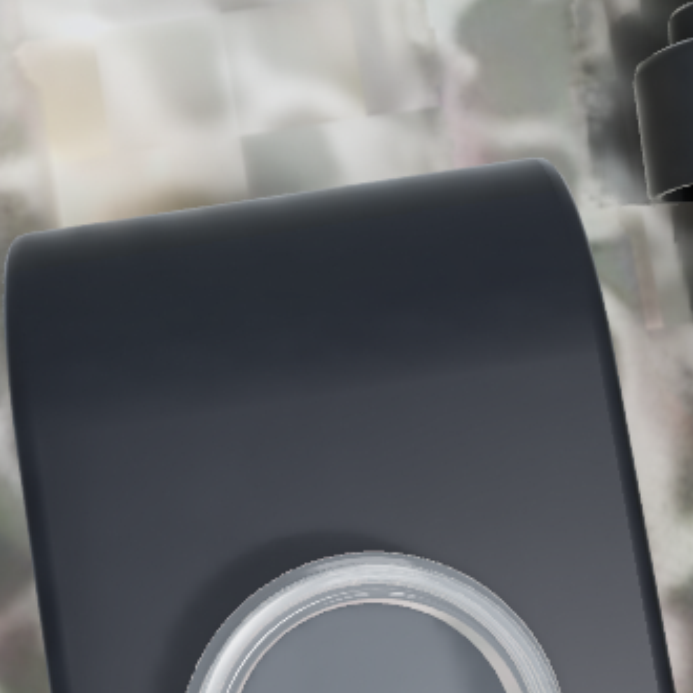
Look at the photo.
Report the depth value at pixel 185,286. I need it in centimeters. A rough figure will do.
approximately 16 cm
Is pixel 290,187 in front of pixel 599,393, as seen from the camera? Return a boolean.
false
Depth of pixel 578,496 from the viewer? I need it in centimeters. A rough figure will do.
approximately 16 cm
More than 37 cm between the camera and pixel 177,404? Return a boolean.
false
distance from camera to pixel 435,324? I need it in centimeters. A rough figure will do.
approximately 16 cm
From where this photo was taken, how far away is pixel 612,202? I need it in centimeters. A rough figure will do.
approximately 27 cm
